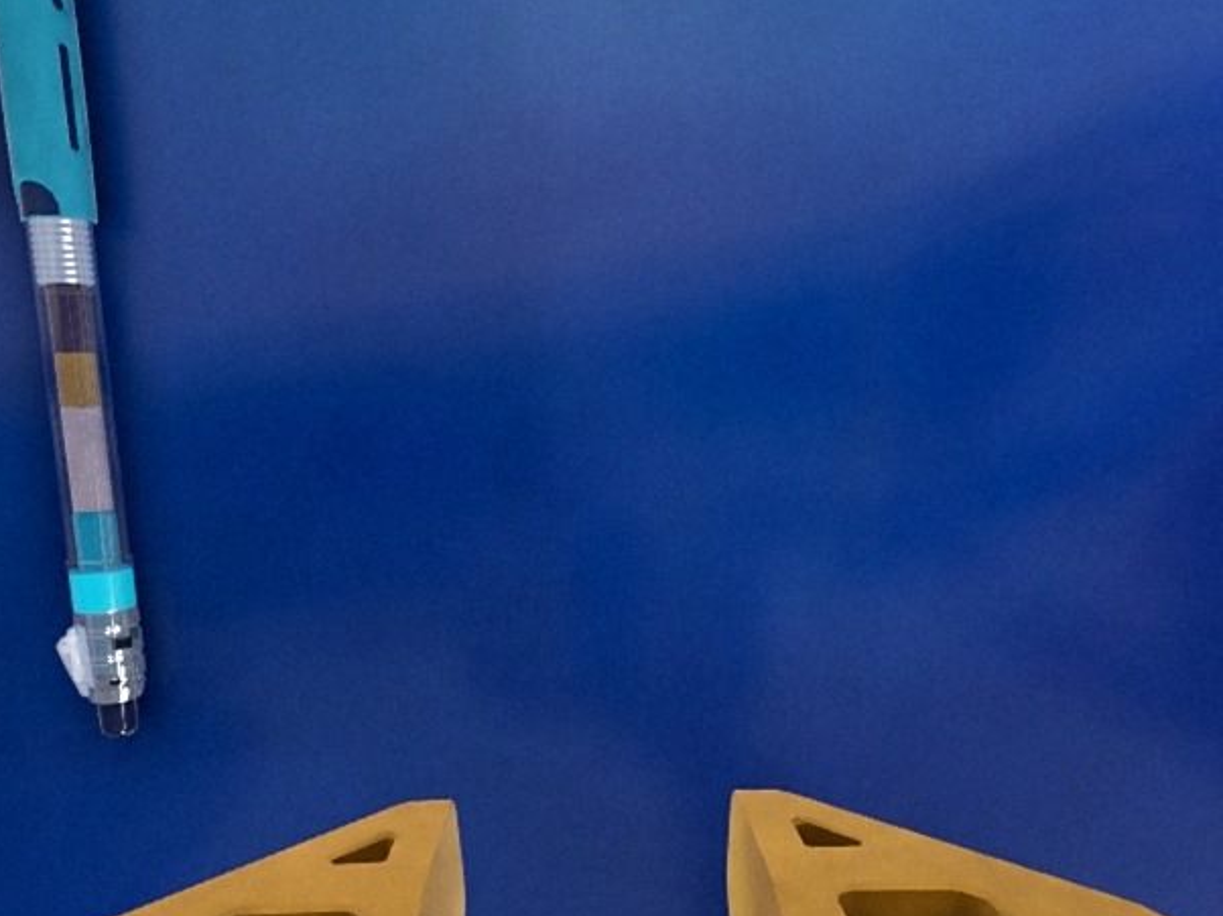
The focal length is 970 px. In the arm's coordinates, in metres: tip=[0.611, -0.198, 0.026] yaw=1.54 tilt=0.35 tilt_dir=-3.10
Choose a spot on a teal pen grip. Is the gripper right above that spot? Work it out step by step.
Teal pen grip: at (53, 167)
Going straight down, the gripper lands at: (596, 635)
Offset right in the picture ≈ -0.078 m
Offset up in the picture ≈ 0.077 m
Picture right, in the arm's axes = (cos(yaw), sin(yaw)) = (cos(1.54), sin(1.54)) = (0.031, 1.000)
Picture up, in the arm's axes = (-sin(yaw), cos(yaw)) = (-1.000, 0.031)
Move = offset right × picture right + offset up × picture up = -0.078 × (0.031, 1.000) + 0.077 × (-1.000, 0.031) = (-0.079, -0.076) m
Goal = tip + move = (0.611, -0.198) + (-0.079, -0.076) = (0.532, -0.274) m
Distance to move = √((-0.079)² + (-0.076)²) = 0.110 m
Lined up (within 0.02 m)? 0.110 ≥ 0.02, so no
